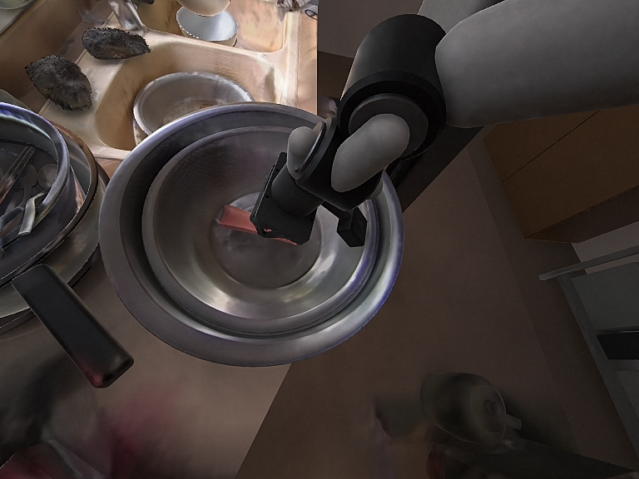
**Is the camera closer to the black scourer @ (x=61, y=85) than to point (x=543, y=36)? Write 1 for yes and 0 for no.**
0

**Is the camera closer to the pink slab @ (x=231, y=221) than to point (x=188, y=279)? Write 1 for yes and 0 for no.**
0

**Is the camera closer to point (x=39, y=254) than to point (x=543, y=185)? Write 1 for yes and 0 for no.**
1

